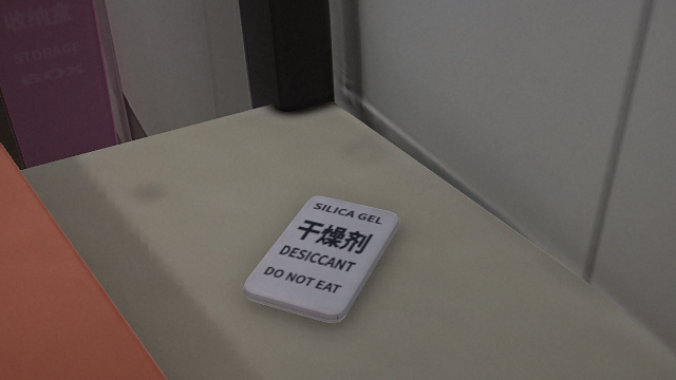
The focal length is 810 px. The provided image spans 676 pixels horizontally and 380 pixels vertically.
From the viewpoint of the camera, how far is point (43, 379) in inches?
5.53

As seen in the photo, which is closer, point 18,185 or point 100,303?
point 100,303

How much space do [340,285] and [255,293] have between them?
0.02 metres

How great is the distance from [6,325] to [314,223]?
3.66 inches

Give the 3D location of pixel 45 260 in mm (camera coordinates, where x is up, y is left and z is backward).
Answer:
(-14, 60, -167)

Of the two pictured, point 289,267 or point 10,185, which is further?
point 289,267

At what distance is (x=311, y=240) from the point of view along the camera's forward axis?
0.717 feet

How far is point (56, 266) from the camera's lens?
16.5 centimetres

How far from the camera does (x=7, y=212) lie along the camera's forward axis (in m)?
0.18

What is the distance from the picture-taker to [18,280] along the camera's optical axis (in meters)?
0.16

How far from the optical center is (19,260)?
6.57 inches

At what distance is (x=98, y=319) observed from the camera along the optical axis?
0.15 meters

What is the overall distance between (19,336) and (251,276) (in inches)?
2.73

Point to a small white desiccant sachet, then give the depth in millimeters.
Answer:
(327, 248), 215 millimeters

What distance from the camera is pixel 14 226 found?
0.18 metres

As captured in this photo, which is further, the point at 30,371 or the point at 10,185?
the point at 10,185

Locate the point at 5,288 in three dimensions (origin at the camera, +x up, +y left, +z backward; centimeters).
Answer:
(-1.9, 6.5, -16.0)
